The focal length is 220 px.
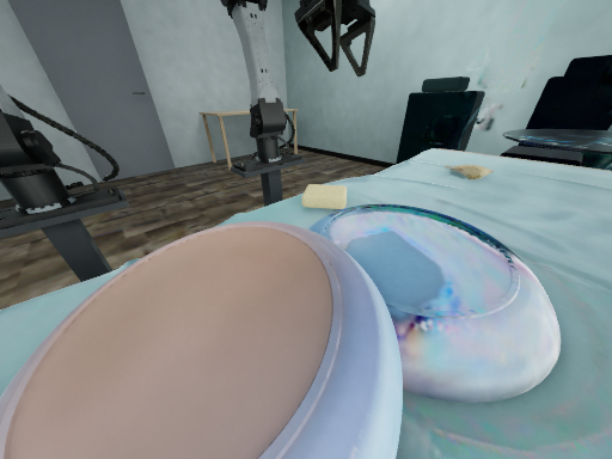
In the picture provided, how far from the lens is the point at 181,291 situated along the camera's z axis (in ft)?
0.509

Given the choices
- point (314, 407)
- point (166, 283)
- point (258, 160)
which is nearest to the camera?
point (314, 407)

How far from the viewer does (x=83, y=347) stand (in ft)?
0.425

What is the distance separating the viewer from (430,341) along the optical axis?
0.142m

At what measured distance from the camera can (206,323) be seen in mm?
130

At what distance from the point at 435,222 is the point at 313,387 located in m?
0.239

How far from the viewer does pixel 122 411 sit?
9.9cm

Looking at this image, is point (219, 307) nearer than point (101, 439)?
No

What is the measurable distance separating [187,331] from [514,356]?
0.205 meters

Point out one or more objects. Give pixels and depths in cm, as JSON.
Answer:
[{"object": "tan brown block", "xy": [478, 173], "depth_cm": 48.8}]

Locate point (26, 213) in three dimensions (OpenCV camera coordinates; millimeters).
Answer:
(-454, -26, 353)

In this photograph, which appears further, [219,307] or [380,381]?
[219,307]

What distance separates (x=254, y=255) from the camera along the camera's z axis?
17.6 cm

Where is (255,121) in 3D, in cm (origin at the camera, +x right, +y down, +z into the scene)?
(-12.8, -27.3, 54.8)

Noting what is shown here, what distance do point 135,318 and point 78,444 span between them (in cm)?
6.1

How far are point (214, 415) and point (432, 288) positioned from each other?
0.164 m

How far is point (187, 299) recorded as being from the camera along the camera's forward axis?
14.8 cm

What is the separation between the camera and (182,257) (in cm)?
18.7
